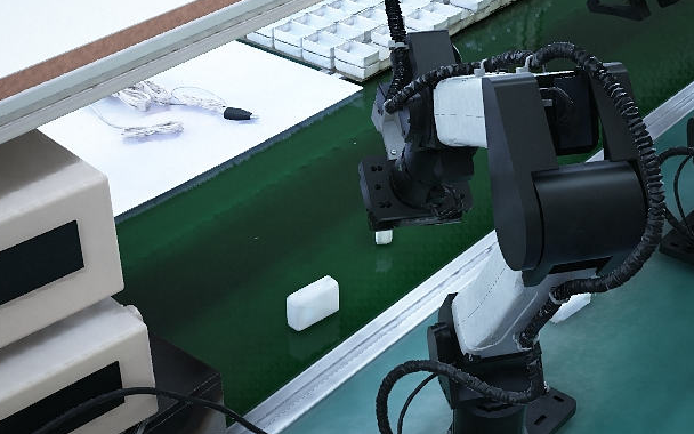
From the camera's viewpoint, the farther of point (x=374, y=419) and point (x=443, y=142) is point (x=374, y=419).
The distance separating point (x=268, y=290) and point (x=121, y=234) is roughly 0.2 m.
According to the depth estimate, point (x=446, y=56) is 1.0 m from the camera.
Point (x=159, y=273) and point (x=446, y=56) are 0.4 m apart.
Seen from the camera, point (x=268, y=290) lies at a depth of 1.2 m.
